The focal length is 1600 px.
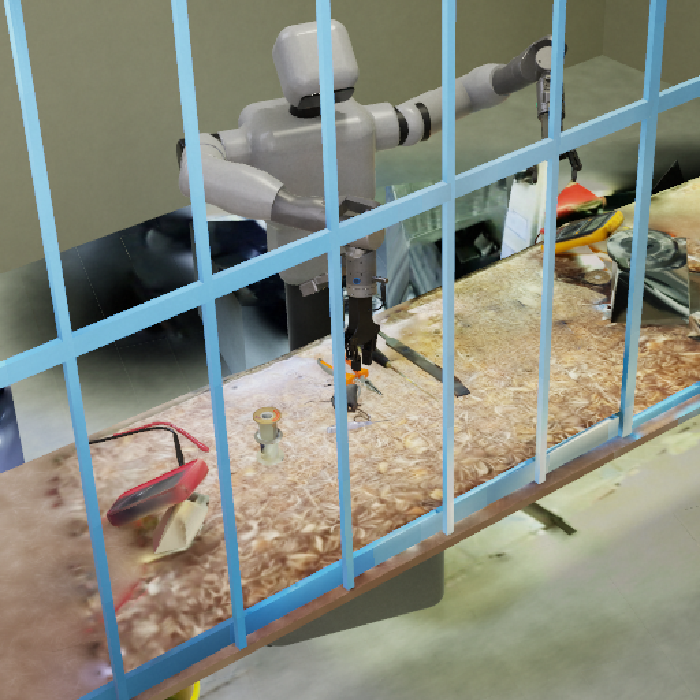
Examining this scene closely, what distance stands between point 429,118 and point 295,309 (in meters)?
0.518

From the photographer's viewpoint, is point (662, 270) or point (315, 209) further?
point (662, 270)

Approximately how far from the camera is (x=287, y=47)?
3143 mm

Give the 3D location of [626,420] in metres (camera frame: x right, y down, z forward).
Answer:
(0.506, 0.129, 2.920)

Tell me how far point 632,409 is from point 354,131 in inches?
32.75

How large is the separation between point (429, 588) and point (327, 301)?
2.619 ft

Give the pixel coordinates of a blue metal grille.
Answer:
[358, 229]

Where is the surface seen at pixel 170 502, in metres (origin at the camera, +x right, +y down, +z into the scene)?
(-0.303, 0.257, 2.693)

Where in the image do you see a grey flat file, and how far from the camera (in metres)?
[398,345], 3.215 metres

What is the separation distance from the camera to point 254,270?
2.184 m

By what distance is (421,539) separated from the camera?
2.714 metres

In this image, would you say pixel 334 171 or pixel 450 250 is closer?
pixel 334 171

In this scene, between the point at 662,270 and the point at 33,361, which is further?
the point at 662,270

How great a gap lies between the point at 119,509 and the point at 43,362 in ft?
2.491

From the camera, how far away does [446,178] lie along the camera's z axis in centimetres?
234.8

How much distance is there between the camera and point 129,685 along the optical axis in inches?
95.27

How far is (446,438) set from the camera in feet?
8.573

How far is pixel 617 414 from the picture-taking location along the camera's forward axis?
2.926m

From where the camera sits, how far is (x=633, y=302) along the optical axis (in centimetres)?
277.5

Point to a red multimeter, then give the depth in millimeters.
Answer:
[171,529], 2728 millimeters
